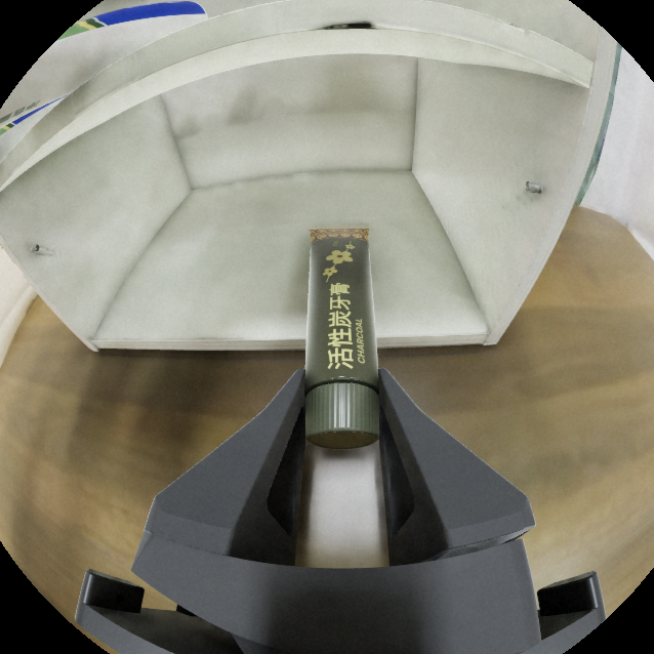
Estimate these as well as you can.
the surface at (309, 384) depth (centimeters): 9.9
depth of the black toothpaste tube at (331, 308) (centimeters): 11.7
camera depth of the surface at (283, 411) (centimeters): 7.5
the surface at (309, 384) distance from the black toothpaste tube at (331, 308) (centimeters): 3.5
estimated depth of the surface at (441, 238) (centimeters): 21.0
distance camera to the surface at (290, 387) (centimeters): 9.0
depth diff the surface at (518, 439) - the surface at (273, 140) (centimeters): -15.4
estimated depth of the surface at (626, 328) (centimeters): 15.0
